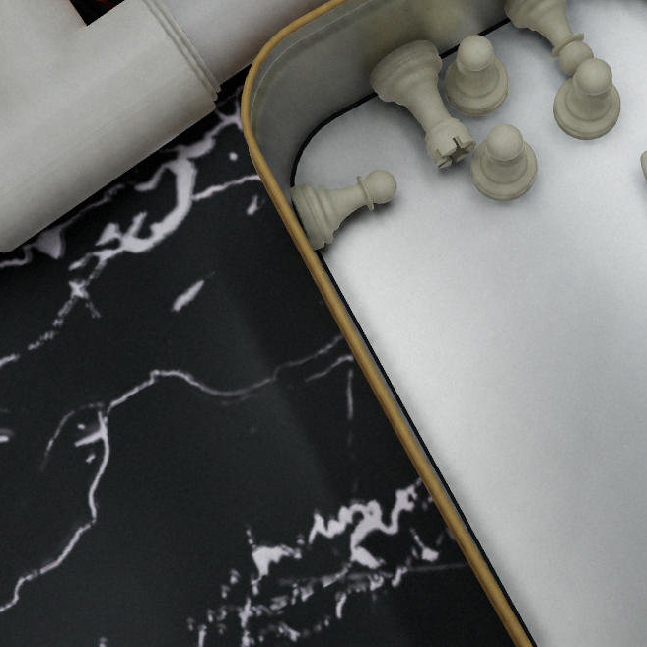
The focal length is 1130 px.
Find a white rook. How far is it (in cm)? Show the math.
Location: (422, 98)
Edges: (393, 50), (459, 160)
Size in pixels = sqrt((459 - 393)^2 + (160 - 50)^2) = 128 px
Physical size ≈ 3.0 cm
Distance = focal length * physical size / size in pixels = 1130 * 3.0 / 128 = 26.5 cm
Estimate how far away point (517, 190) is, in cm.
26.8
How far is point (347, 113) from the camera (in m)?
0.28
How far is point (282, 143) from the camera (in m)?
0.27
